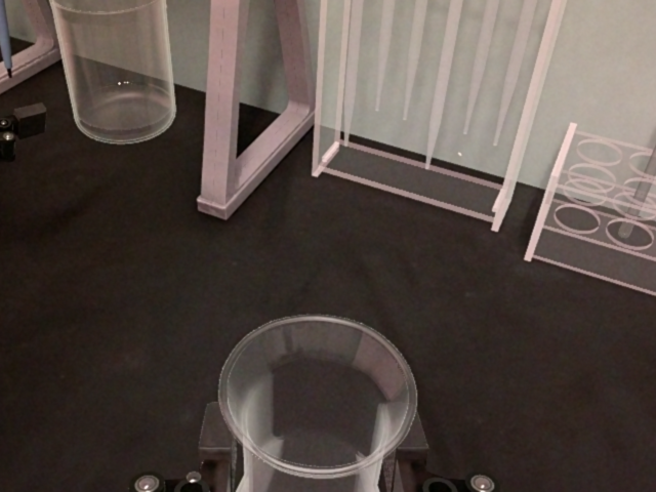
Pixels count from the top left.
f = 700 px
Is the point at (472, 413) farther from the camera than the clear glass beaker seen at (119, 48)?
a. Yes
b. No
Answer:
b
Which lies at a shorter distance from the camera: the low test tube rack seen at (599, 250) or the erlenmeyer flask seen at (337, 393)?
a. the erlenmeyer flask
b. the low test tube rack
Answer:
a
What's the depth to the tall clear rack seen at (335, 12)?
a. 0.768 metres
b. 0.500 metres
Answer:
b
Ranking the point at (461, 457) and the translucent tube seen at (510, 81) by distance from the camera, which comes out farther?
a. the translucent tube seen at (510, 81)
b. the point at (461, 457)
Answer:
a
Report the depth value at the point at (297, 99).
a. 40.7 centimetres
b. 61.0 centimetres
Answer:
b
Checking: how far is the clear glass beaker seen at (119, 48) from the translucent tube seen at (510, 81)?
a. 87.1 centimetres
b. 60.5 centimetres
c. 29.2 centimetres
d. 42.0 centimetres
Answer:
c
